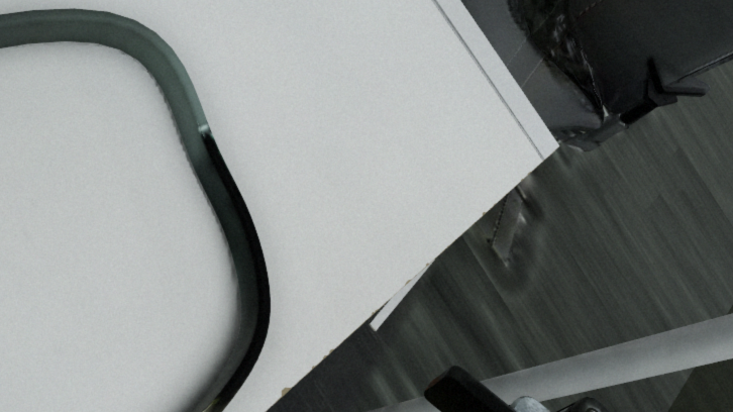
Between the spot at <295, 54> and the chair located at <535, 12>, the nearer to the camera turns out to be the spot at <295, 54>.
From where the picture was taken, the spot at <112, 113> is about 0.17 metres away.
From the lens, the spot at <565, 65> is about 2.03 metres away.
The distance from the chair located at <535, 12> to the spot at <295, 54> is 1.93 metres.
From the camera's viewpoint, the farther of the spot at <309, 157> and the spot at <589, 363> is the spot at <589, 363>.
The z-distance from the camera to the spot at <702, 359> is 0.61 metres.
